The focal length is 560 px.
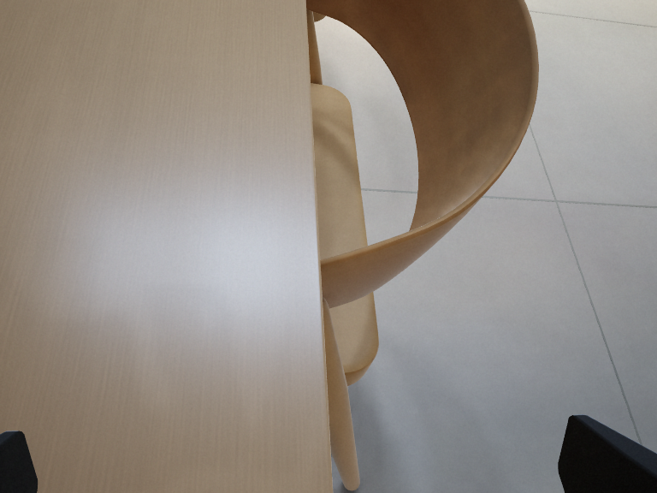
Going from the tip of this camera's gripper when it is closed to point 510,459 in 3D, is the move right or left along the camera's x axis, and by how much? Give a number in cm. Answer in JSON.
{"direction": "right", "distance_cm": 34.0}

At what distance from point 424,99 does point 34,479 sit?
0.567m

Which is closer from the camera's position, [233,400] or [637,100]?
[233,400]

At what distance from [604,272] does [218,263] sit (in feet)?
4.089

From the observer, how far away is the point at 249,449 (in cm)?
24.7

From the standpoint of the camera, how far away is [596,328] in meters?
1.232

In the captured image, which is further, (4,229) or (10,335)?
(4,229)

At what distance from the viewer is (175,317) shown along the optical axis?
0.898 ft

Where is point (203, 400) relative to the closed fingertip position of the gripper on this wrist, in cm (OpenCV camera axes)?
(-5.2, 3.2, 14.9)

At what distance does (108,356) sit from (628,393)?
117.8 centimetres

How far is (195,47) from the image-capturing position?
0.380 metres

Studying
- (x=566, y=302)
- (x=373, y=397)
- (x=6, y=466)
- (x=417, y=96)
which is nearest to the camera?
(x=6, y=466)

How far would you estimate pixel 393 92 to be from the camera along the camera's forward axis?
153.7 centimetres

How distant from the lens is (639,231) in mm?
1414

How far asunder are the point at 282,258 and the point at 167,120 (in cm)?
11.7

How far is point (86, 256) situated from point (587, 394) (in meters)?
1.112

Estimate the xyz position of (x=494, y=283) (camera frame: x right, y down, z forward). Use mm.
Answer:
(366, 82, 1248)

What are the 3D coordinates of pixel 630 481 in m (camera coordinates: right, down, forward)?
(0.046, 0.035, 0.085)

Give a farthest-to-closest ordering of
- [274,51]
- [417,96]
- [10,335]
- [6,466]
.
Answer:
[417,96] > [274,51] > [10,335] > [6,466]

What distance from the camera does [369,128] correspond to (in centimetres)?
144.3

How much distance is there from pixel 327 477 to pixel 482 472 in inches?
34.46

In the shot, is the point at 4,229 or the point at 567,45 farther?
the point at 567,45

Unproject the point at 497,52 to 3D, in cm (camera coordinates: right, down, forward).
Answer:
(15.2, -17.4, 50.7)

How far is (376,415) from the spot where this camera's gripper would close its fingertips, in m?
0.979

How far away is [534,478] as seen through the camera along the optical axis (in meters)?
1.029

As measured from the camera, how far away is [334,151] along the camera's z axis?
76.5cm

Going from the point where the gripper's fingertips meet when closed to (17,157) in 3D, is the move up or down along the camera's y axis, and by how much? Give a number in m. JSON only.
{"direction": "up", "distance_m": 0.086}
